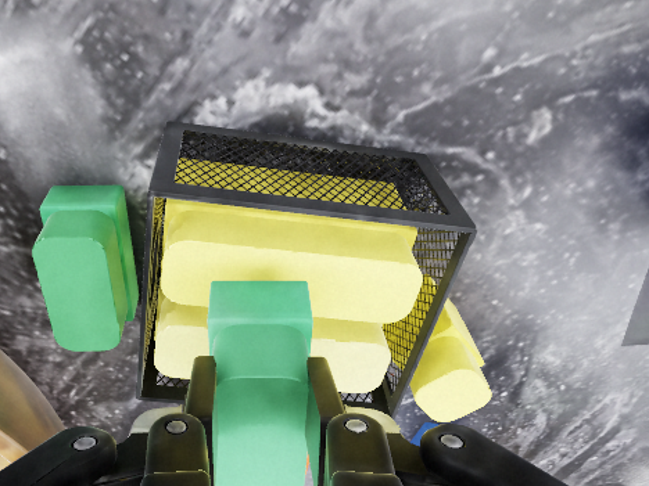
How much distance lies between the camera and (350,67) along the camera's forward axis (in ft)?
0.714

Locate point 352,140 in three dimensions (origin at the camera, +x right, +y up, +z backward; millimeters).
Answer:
(11, 43, -235)

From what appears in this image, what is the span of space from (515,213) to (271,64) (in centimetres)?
13.3

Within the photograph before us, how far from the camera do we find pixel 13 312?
26.0cm

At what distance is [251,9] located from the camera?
20.0 centimetres

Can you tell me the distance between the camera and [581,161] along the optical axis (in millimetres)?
257

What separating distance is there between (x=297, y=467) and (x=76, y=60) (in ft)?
0.542

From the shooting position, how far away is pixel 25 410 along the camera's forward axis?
8.21 inches

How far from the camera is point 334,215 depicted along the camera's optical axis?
18.3 centimetres

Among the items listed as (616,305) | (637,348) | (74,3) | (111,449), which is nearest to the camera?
(111,449)

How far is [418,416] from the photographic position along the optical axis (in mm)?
342

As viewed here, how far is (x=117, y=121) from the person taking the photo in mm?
215

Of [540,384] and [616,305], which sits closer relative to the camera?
[616,305]

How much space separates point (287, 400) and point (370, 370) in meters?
0.078

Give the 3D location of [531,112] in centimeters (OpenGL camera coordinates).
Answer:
(8.3, 5.4, -24.1)

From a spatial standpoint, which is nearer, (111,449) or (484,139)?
(111,449)

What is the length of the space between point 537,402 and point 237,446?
0.237 metres
